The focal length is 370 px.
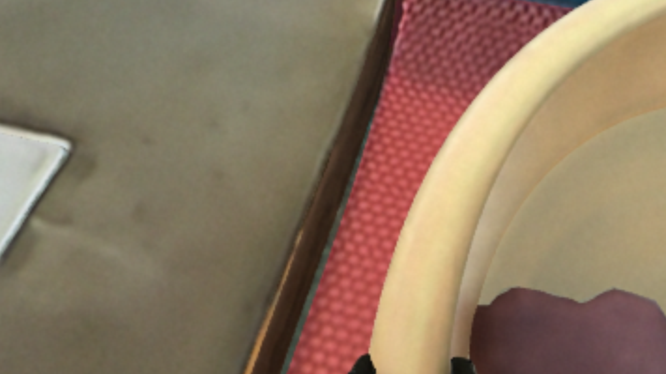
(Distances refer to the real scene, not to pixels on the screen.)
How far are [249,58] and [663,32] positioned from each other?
0.245 m

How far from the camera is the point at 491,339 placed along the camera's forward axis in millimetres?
128

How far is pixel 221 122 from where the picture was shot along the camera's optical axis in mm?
267

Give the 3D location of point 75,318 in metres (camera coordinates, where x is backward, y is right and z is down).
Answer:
(-0.227, -0.126, 0.070)

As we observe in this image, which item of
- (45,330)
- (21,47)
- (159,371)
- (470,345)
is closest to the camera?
(470,345)

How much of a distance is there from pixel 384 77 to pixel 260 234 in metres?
0.149

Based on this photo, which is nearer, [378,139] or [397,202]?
[397,202]

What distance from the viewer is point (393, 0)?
0.295 m

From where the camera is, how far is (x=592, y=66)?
12.4 cm

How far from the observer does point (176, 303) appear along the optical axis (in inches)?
8.63

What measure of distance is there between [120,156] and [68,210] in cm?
4.1

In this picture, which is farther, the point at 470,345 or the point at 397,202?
the point at 397,202

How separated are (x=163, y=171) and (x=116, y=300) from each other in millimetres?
78

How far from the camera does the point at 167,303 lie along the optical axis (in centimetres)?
22.0

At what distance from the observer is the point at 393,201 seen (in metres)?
0.242

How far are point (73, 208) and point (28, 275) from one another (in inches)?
1.60

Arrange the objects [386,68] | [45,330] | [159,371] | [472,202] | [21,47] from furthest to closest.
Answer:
[21,47]
[386,68]
[45,330]
[159,371]
[472,202]

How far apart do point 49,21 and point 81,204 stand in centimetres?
15.4

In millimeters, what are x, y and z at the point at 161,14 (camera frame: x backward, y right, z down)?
(-319, -114, -126)

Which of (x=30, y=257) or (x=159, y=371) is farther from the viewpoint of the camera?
(x=30, y=257)

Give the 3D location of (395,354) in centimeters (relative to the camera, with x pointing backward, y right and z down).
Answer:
(-8.4, 1.6, 4.0)

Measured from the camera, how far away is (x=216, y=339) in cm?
20.6

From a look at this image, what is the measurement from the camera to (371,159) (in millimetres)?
259
